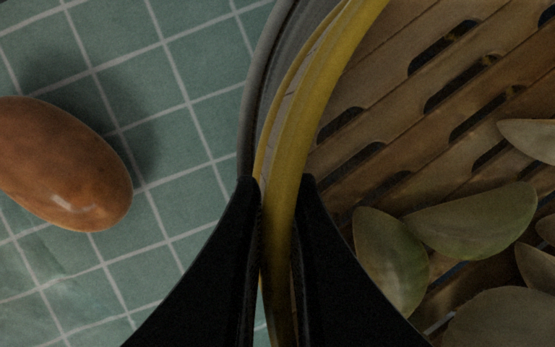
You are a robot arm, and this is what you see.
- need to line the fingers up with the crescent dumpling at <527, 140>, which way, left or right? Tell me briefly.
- Right for the crescent dumpling at <527, 140>.
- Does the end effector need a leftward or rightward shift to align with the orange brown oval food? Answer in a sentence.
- The answer is left.
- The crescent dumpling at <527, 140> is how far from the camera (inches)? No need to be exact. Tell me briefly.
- Somewhere near 5 inches.
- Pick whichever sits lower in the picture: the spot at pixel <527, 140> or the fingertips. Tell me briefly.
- In the picture, the fingertips appear lower than the spot at pixel <527, 140>.
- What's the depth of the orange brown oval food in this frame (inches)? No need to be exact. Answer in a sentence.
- Its depth is about 8 inches.
